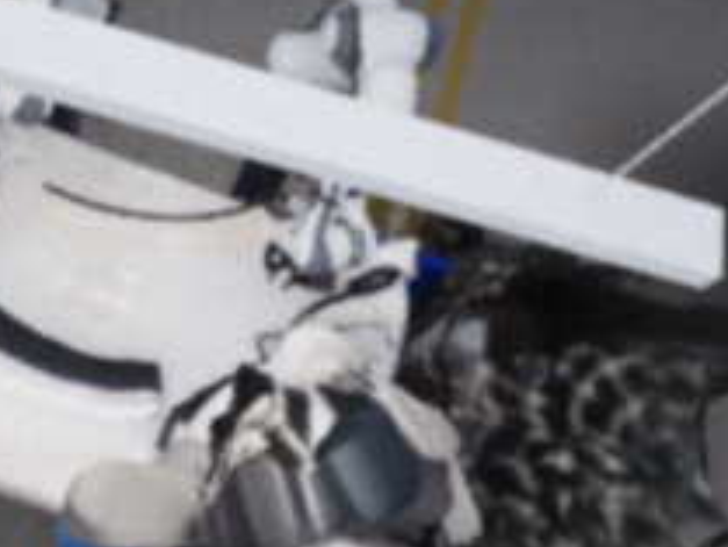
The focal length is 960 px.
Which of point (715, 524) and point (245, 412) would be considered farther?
point (715, 524)

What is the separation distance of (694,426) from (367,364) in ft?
3.011

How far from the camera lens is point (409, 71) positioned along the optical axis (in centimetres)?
176.9

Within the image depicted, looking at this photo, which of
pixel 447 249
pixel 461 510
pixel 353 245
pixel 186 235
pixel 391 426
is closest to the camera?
pixel 391 426

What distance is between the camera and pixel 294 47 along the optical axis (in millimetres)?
2062

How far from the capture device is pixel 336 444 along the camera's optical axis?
65.41 inches

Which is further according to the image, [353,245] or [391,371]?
[391,371]

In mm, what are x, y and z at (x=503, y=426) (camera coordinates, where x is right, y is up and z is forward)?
(357, -400, 2576)

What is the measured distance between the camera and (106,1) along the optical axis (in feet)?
7.840

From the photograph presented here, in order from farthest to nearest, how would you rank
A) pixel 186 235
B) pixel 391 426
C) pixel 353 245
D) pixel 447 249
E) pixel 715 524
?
pixel 447 249, pixel 715 524, pixel 186 235, pixel 353 245, pixel 391 426

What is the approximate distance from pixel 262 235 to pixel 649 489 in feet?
3.731

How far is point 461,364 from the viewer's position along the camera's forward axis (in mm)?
2695

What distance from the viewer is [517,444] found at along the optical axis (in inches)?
100.36

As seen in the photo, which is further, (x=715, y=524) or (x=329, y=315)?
(x=715, y=524)

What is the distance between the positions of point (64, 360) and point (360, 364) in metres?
0.665

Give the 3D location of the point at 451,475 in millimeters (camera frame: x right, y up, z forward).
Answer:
(182, -425, 2056)

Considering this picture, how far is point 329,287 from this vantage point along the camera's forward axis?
2.300 metres

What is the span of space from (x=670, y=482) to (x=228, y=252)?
4.035 ft

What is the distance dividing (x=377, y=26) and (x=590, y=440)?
1.265 meters

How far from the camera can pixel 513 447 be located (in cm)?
254.5

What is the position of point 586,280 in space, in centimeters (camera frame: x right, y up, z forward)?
(62.5, -2.5, 290.9)

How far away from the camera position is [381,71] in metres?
1.754

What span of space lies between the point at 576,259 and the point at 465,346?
0.542 metres
